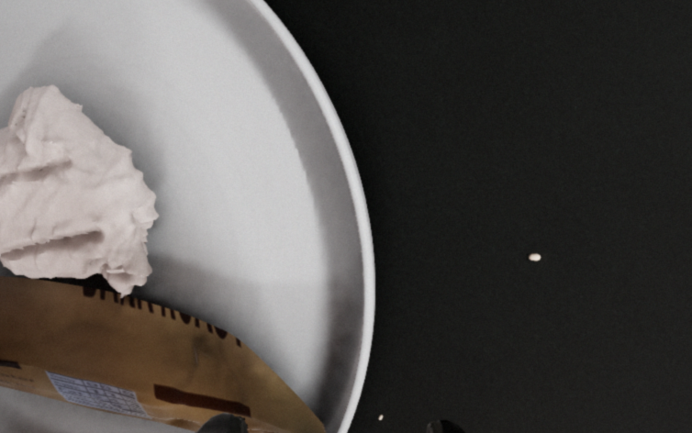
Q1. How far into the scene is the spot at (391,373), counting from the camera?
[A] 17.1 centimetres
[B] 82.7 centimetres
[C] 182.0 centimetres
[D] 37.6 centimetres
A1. [A] 17.1 centimetres

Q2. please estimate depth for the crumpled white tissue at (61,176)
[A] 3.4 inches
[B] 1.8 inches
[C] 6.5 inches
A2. [C] 6.5 inches

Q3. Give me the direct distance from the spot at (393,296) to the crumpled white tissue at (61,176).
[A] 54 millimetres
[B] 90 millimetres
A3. [B] 90 millimetres

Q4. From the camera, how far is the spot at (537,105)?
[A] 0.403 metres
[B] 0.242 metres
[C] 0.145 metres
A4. [C] 0.145 metres

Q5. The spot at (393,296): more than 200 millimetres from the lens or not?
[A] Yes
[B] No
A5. [B] No

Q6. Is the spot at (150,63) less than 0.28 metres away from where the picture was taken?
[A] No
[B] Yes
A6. [B] Yes

